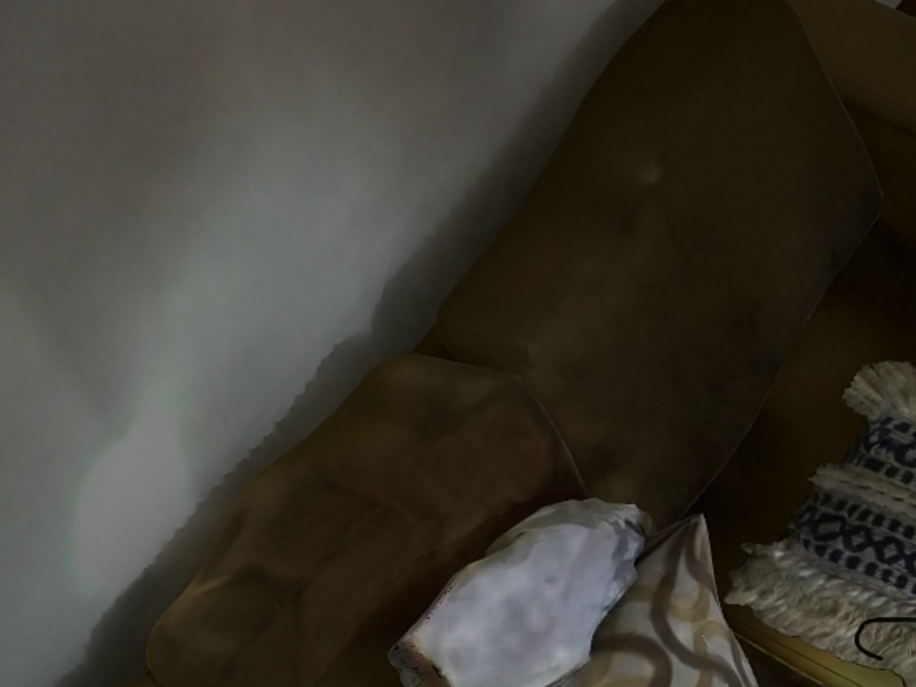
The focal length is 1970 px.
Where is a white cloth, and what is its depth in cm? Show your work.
Location: (530, 574)
Edge pixels: (486, 552), (582, 666)
Apparent size = √((582 - 486)² + (666 - 552)²) = 149 px
Physical size ≈ 18.1 cm
Depth = focal length × physical size / apparent size = 1970 × 18.1 / 149 = 239.3 cm
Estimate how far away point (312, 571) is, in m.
2.313
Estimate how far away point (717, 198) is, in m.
2.588
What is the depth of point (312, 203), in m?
2.309
